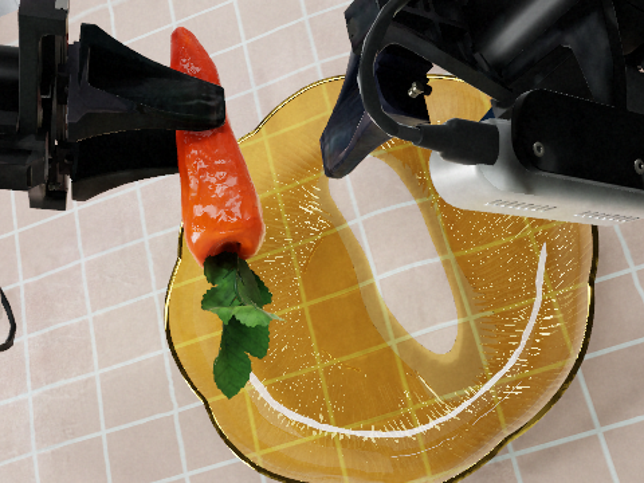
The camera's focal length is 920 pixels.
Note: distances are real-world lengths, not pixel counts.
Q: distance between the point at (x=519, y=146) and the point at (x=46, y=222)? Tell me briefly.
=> approx 44.4 cm
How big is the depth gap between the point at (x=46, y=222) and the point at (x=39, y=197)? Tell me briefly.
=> That's about 15.4 cm.
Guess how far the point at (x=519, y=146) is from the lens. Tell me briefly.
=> Somewhere near 27.1 cm.
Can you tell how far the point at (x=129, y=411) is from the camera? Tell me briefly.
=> Roughly 57.1 cm from the viewpoint.
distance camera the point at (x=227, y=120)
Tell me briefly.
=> Roughly 44.8 cm from the viewpoint.
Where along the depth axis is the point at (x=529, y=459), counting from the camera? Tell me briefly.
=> Somewhere near 49.2 cm.
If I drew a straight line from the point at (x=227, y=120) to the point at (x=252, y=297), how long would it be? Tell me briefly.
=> It's about 8.9 cm.
